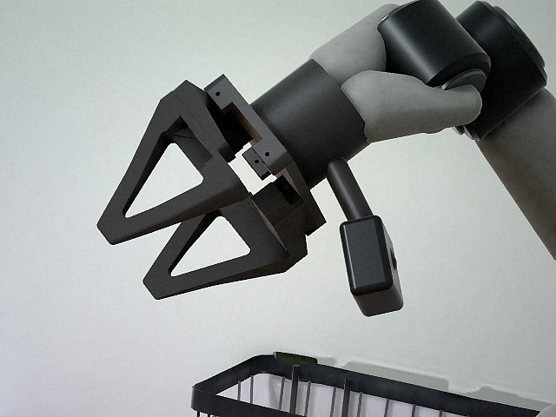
<question>distance from camera to the black wire organizer seen at (201, 392)? Answer in a sentence.</question>
<answer>The distance between the lens and the black wire organizer seen at (201, 392) is 1.48 m.</answer>
<question>distance from camera to pixel (278, 182)? Answer in a sentence.</question>
<answer>The distance between the lens and pixel (278, 182) is 1.15 m.</answer>
<question>distance from camera to pixel (372, 307)? Answer in a sentence.</question>
<answer>The distance between the lens and pixel (372, 307) is 1.12 m.</answer>
<question>distance from camera to pixel (367, 385)? Answer in a sentence.</question>
<answer>The distance between the lens and pixel (367, 385) is 1.56 m.</answer>
<question>distance from camera to pixel (467, 18)? Answer in a sentence.</question>
<answer>The distance between the lens and pixel (467, 18) is 1.22 m.</answer>
<question>distance from camera to pixel (281, 373)? Answer in a sentence.</question>
<answer>The distance between the lens and pixel (281, 373) is 1.59 m.</answer>
